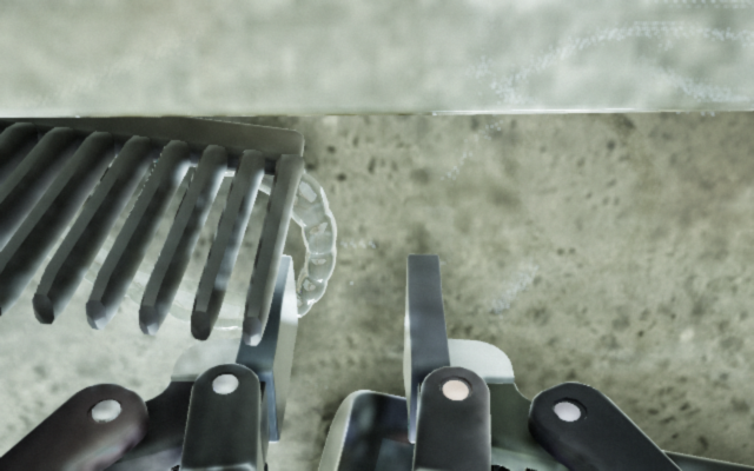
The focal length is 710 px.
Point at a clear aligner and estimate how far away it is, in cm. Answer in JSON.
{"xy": [318, 213], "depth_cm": 16.3}
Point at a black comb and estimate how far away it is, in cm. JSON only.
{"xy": [60, 150], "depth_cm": 14.2}
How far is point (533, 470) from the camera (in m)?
0.12
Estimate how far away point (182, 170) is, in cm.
14.5
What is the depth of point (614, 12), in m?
0.08
